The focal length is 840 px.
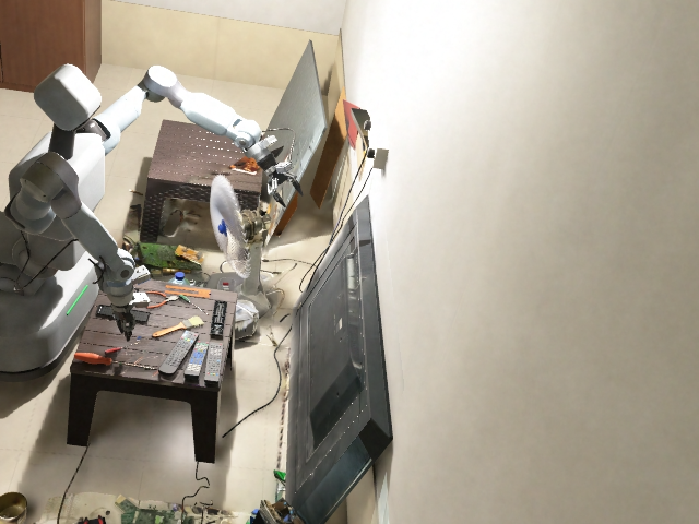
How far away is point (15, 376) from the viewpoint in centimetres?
276.2

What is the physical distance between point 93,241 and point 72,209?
113 mm

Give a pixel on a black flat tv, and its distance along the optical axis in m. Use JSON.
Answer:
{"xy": [348, 313], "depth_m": 2.607}

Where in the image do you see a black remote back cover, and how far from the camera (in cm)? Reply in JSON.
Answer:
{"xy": [221, 318], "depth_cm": 277.6}

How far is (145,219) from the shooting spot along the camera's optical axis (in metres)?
3.418

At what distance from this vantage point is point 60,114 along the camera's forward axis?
7.742ft

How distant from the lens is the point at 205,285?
3.351 metres

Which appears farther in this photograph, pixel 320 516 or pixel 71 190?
pixel 320 516

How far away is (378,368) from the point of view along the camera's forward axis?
7.794 ft

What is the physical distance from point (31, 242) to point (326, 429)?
43.02 inches

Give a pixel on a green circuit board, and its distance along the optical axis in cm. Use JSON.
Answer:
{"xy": [164, 253], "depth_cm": 343.9}

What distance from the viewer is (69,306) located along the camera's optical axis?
2.851 m

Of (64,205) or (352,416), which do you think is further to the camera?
(352,416)

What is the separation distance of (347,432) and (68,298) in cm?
112.8

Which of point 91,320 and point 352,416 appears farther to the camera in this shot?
point 91,320

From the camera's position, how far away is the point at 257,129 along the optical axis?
2.983 metres

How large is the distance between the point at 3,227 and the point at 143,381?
28.10 inches

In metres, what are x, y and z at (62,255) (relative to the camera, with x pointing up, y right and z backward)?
(0.019, -0.903, -2.645)

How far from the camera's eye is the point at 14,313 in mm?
2728

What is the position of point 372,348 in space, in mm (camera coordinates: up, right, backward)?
(-252, 68, -2434)
